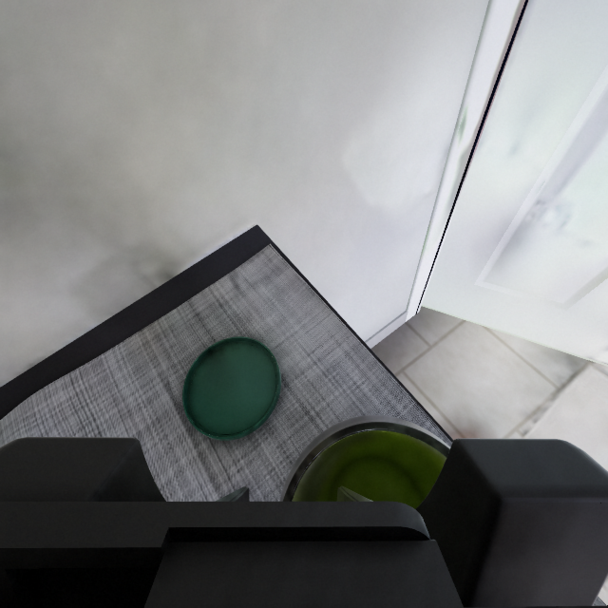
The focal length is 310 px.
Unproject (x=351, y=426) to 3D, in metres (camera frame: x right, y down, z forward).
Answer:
(0.021, 0.055, 0.140)

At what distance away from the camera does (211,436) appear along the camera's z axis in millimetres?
248

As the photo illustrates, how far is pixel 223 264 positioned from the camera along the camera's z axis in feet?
1.126

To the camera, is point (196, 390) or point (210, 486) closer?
point (210, 486)

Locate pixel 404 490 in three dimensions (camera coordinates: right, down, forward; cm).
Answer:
(6.7, 12.5, 20.8)

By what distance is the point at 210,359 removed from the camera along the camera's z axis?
286mm

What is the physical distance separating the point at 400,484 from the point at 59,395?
306 mm

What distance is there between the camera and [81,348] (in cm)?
32.1

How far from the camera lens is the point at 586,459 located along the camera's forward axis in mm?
45

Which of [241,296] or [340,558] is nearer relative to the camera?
[340,558]

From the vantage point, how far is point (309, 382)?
26.3cm

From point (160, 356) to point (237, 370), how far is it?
0.083 m

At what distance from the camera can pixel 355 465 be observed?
0.719ft

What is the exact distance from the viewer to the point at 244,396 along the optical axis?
26.4cm

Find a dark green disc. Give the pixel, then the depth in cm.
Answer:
[218, 388], 27.1 cm

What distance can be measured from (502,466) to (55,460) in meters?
0.061

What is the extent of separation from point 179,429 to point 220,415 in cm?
3.8

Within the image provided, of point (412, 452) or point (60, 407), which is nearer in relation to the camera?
point (412, 452)
